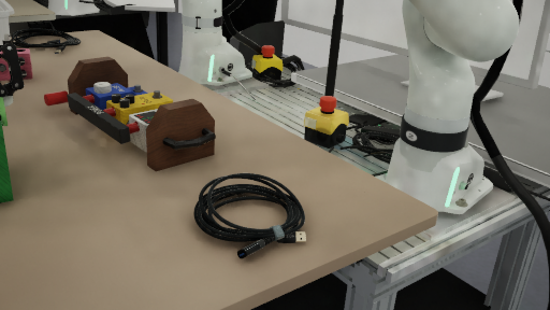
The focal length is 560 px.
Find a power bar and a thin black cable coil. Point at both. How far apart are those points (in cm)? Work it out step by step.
Power bar: pixel (103, 121), depth ≈ 83.9 cm
Thin black cable coil: pixel (71, 39), depth ≈ 146.0 cm
Gap across the image ≈ 37.4 cm
Depth gap = 146.0 - 83.9 = 62.1 cm
Straight-line distance = √(gap across the image² + depth gap²) = √(37.4² + 62.1²) = 72.5 cm
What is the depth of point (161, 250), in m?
0.629
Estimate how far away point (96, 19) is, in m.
2.484
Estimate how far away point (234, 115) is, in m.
1.032
